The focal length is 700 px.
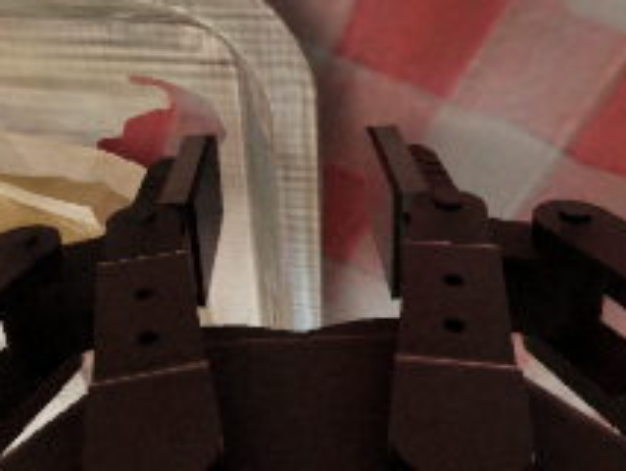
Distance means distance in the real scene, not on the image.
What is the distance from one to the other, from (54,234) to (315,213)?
7.2cm

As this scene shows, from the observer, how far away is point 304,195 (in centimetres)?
16.6

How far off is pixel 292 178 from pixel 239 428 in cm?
9.4

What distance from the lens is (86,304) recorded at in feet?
0.37

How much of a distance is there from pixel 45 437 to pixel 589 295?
0.08 metres

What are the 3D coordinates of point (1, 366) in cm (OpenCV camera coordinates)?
(-5.1, 2.1, 11.4)

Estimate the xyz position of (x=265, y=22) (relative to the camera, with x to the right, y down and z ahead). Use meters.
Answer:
(-0.010, -0.044, 0.138)

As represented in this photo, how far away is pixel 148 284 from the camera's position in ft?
0.29

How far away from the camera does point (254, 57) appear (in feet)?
0.47

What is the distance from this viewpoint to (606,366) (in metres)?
0.11

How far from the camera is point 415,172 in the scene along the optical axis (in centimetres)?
13.0

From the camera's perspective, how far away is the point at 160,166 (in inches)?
5.74

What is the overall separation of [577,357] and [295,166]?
0.07 metres

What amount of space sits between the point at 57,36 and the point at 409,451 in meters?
0.14

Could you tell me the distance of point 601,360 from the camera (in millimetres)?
112

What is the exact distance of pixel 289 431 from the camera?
0.247 feet

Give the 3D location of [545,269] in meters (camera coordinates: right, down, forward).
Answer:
(0.035, 0.004, 0.110)
